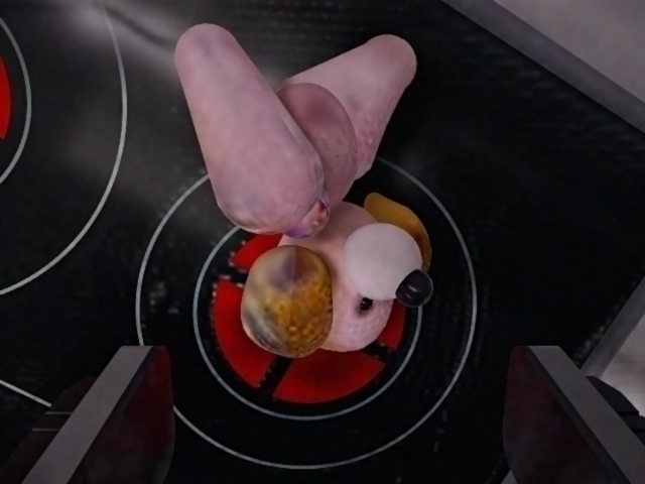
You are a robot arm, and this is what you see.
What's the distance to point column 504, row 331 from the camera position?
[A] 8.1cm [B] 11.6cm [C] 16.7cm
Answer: C
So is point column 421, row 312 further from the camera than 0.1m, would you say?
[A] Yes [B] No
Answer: A
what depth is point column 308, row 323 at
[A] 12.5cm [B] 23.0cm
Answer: A
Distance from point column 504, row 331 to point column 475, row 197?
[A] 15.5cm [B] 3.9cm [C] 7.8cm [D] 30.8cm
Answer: B
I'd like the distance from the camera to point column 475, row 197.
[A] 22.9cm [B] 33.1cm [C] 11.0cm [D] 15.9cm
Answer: D
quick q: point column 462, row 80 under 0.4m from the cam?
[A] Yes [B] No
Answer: A
